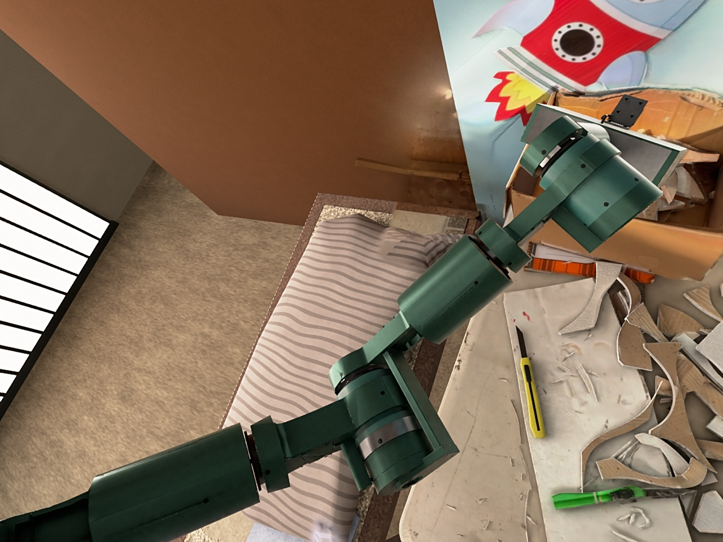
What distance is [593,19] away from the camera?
57.3 cm

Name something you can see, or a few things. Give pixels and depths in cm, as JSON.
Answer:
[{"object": "green craft knife", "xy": [564, 499], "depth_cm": 56.5}, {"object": "curved scrap", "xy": [605, 436], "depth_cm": 57.6}, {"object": "yellow craft knife", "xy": [526, 370], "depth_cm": 64.8}]

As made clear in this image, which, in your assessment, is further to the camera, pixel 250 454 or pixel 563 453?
pixel 563 453

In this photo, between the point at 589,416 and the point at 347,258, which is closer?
the point at 589,416

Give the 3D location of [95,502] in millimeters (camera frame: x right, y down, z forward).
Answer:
(-191, 166, 289)

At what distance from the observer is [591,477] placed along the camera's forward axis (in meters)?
0.572

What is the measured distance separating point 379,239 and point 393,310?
7.90 inches

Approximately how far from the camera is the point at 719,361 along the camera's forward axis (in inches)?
21.95

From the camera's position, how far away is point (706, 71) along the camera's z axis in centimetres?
57.7

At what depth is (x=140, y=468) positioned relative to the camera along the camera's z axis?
1.019 ft

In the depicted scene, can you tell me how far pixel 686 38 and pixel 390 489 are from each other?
2.259ft

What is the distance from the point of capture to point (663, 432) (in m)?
0.552

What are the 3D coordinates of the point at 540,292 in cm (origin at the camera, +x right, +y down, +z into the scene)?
(31.0, 3.8, 69.9)

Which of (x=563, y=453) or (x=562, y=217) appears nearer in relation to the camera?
(x=562, y=217)

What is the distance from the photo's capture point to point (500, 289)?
34.8cm

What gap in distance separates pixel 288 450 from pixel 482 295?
211 millimetres

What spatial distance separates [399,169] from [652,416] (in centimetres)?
95.1

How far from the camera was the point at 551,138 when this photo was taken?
1.039 ft
